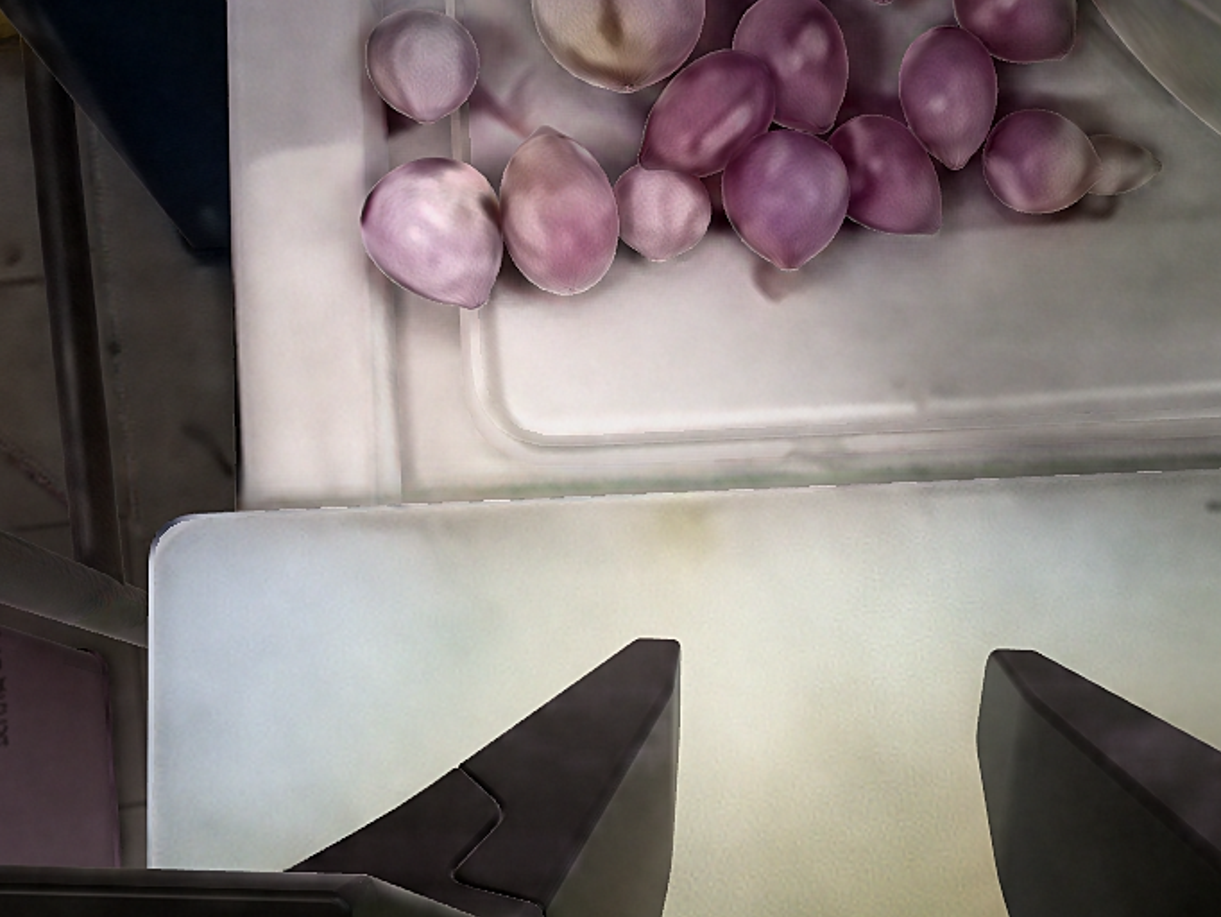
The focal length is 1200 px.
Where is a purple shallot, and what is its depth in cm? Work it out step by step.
Pixel: (430, 212)
Opposite edges: (361, 210), (502, 245)
Size in pixels = √((502 - 361)² + (245 - 210)²) = 145 px
Actual size ≈ 2.7 cm
Depth = focal length · actual size / size in pixels = 1200 · 2.7 / 145 = 22.3 cm
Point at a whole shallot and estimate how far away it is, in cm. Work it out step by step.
Pixel: (779, 25)
Opposite edges: (771, 77), (843, 36)
Size in pixels = √((843 - 771)² + (77 - 36)²) = 83 px
Actual size ≈ 1.8 cm
Depth = focal length · actual size / size in pixels = 1200 · 1.8 / 83 = 26.0 cm
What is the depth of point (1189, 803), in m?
0.075
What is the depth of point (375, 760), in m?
0.220
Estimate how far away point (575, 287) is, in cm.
23.9
